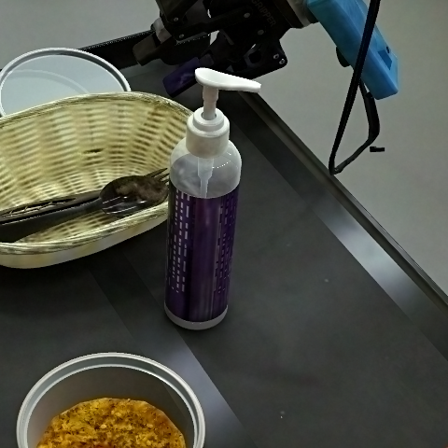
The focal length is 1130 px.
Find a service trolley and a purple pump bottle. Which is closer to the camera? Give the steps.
Service trolley: at (350, 229), depth ≈ 89.6 cm
Purple pump bottle: at (198, 215), depth ≈ 73.5 cm
Comparison: 73.5 < 89.6
Closer: purple pump bottle
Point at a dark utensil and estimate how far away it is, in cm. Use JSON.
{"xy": [120, 201], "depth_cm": 89.5}
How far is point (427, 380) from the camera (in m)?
0.786
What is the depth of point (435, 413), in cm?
76.5
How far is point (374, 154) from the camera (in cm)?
224.2
